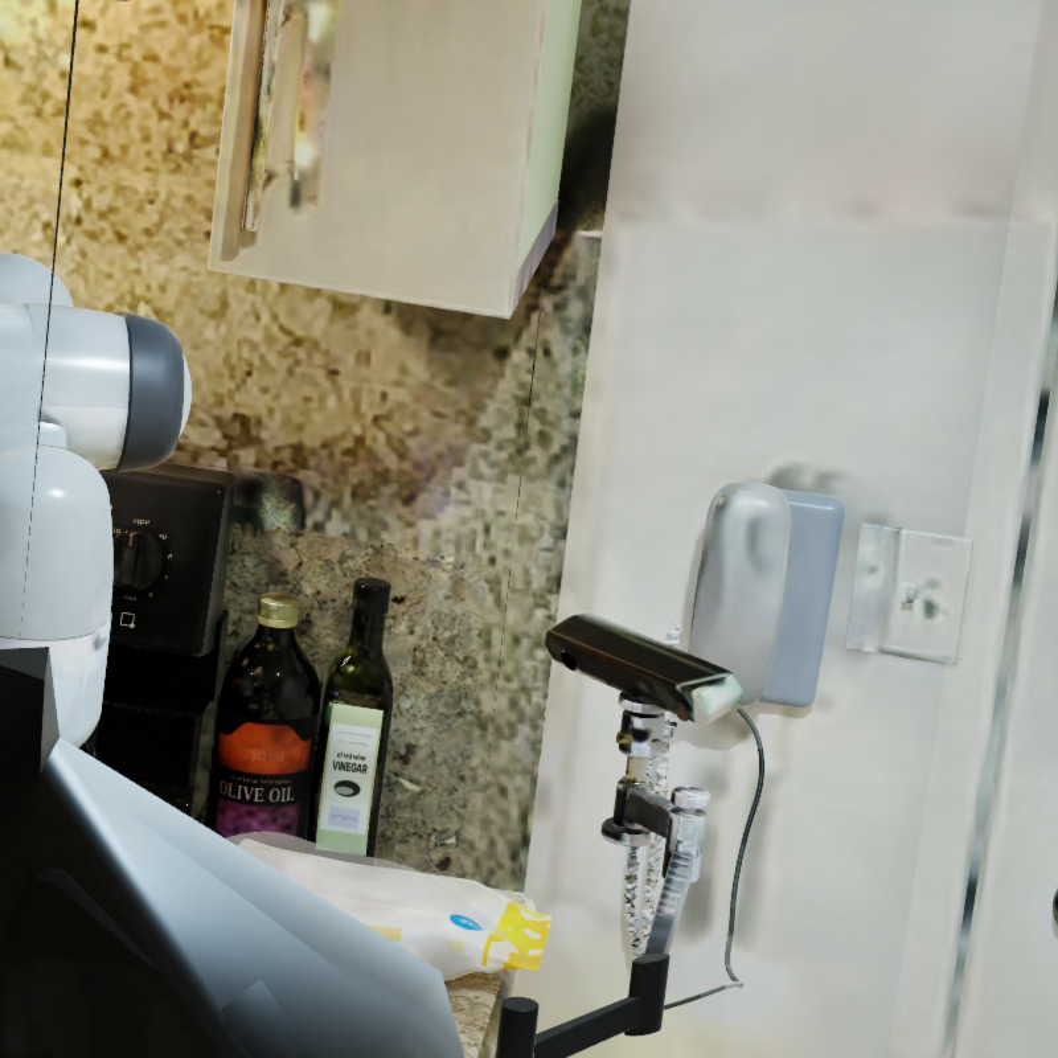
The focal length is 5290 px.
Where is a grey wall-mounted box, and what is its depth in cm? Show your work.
Position in the image: (759, 560)
Opposite edges: (695, 587), (782, 598)
Size in pixels = √((782 − 695)² + (598 − 587)²) = 88 px
Actual size ≈ 7.3 cm
Depth = focal length × actual size / size in pixels = 5290 × 7.3 / 88 = 438.8 cm
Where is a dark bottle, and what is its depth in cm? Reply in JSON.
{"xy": [347, 722], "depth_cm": 442.0}
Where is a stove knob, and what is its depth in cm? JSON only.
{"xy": [140, 561], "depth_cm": 436.1}
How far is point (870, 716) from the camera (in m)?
4.492
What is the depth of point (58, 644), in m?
3.369
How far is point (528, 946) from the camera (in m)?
4.316
